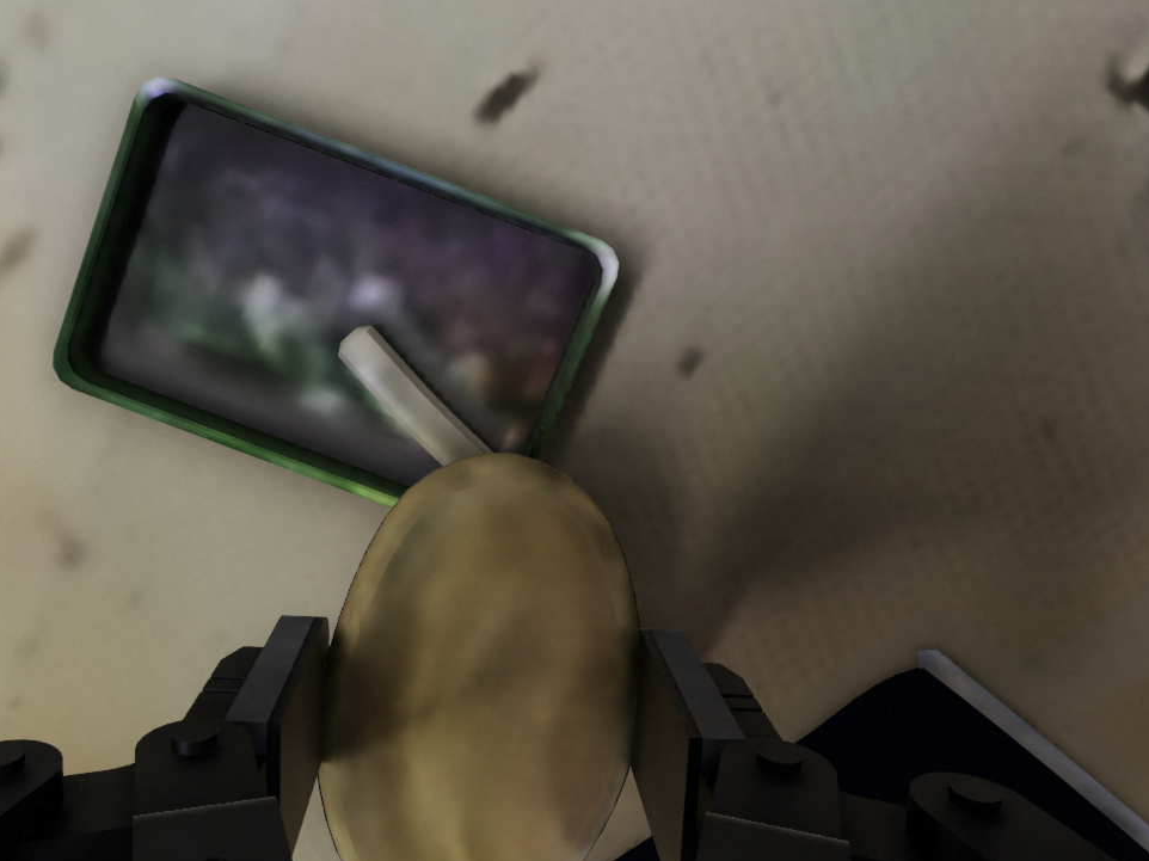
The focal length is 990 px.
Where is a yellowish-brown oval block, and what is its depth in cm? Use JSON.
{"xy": [455, 644], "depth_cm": 14.5}
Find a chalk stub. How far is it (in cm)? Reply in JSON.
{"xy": [355, 352], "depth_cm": 17.1}
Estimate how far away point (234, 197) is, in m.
0.172
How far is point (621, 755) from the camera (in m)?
0.147
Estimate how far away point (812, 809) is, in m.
0.098
